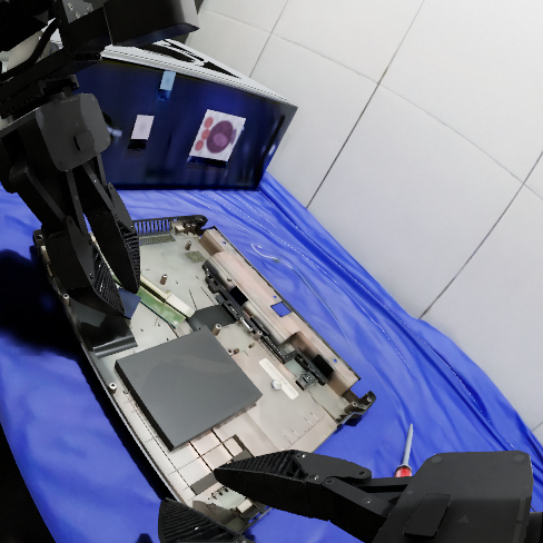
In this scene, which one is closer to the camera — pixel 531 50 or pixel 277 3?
pixel 531 50

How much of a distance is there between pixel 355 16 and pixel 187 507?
28.65 inches

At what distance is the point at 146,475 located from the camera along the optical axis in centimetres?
21.4

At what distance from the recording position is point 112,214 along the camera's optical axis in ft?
0.851

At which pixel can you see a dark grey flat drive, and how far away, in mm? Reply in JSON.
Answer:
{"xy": [193, 395], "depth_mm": 268}

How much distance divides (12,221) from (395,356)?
0.521 meters

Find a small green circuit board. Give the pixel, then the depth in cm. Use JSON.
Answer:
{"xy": [156, 296], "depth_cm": 34.2}

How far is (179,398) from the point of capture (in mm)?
259

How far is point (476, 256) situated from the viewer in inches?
19.11

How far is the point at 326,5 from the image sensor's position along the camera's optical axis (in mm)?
551

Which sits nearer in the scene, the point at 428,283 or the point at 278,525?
the point at 278,525

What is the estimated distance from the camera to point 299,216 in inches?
25.95

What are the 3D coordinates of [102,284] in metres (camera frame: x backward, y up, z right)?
(-0.237, -0.011, -0.123)

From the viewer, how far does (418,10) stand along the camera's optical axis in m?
0.448

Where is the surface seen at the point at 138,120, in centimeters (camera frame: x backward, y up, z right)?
(-40.2, 19.4, -17.0)

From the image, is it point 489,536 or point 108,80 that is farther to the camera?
point 108,80

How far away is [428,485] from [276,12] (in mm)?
827

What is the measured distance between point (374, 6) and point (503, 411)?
72.9 cm

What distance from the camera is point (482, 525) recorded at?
7.6cm
